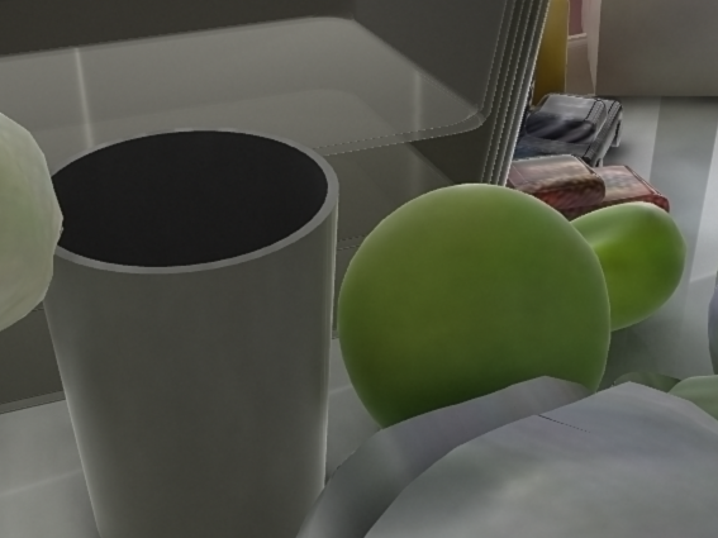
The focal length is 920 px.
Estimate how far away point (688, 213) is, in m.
0.307
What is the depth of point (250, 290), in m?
0.150
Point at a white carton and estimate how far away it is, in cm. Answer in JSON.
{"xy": [638, 42], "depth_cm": 39.0}
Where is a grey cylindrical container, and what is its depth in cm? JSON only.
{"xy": [236, 267], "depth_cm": 14.6}
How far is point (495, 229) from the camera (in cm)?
18.4
